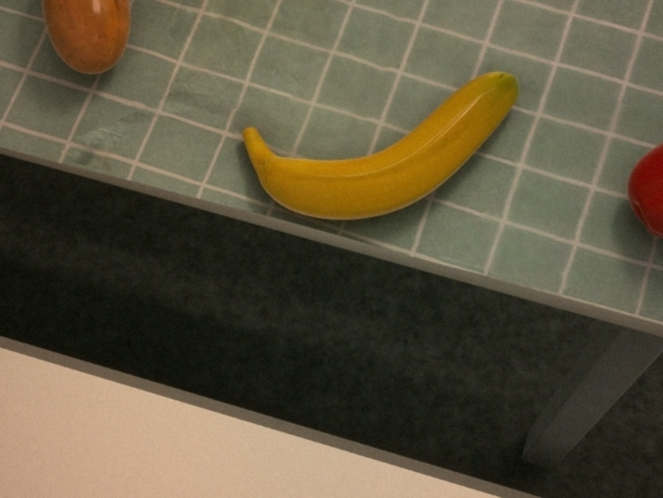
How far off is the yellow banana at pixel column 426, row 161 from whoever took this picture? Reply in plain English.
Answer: Around 0.74 m.
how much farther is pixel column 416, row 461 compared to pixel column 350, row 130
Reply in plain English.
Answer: Something like 0.60 m.
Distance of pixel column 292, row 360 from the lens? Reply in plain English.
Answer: Around 1.51 m.
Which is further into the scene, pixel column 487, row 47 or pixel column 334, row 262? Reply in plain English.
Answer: It would be pixel column 334, row 262.
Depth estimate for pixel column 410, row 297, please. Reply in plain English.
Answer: Approximately 1.53 m.
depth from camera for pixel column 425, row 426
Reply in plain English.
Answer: Depth: 1.47 m.
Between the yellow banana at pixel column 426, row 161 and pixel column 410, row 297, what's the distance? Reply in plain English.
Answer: They're about 0.80 m apart.
